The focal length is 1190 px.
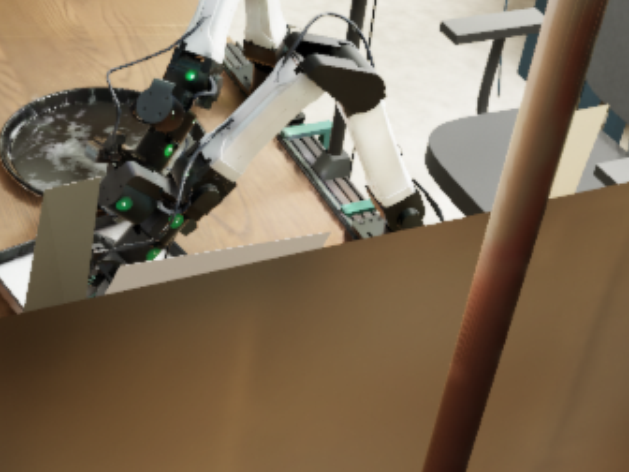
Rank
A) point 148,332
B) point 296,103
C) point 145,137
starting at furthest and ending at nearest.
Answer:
point 145,137 > point 296,103 > point 148,332

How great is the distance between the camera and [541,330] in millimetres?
1168

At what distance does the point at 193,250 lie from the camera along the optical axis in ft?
6.16

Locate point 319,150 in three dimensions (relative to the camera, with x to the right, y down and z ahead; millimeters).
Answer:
(8, -151, 2105)

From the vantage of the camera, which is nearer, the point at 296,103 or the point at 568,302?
the point at 568,302

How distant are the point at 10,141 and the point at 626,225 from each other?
122.6 centimetres

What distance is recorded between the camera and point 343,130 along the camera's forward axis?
2.01m

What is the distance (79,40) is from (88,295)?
2.664 feet

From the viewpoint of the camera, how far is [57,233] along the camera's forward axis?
82.5cm

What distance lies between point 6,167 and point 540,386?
1.06 metres

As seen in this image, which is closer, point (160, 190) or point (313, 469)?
point (313, 469)

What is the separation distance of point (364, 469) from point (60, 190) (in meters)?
0.51

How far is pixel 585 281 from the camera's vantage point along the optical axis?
3.774 ft

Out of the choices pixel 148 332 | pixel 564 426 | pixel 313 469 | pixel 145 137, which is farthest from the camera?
pixel 145 137

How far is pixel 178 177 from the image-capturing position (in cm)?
161.8

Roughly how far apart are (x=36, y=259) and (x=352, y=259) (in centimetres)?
27.1

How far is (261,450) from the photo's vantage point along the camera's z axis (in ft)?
3.55

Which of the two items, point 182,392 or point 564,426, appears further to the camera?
point 564,426

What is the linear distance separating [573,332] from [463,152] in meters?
1.50

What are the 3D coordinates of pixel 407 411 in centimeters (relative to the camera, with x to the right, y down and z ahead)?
(8.8, 16.7, 114.8)

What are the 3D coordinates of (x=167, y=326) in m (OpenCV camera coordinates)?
(-0.115, 0.071, 0.930)

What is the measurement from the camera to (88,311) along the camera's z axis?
0.88 meters

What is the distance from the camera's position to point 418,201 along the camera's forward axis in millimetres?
1779
